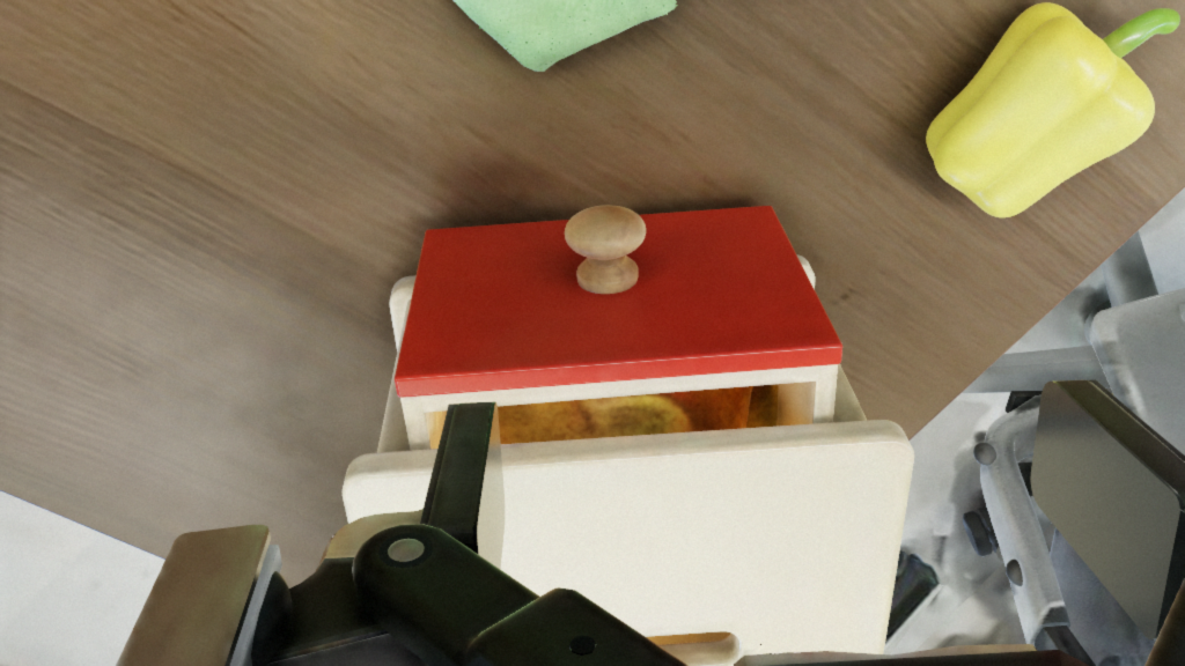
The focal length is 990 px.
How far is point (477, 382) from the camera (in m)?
0.252
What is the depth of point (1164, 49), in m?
0.319
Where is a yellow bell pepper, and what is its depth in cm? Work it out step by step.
Pixel: (1058, 93)
Edges: (997, 44), (1124, 147)
Size in pixels = √((1124 - 997)² + (147 - 44)²) = 164 px
Actual size ≈ 4.8 cm
Depth = focal length × actual size / size in pixels = 990 × 4.8 / 164 = 29.0 cm
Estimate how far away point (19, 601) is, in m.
1.356
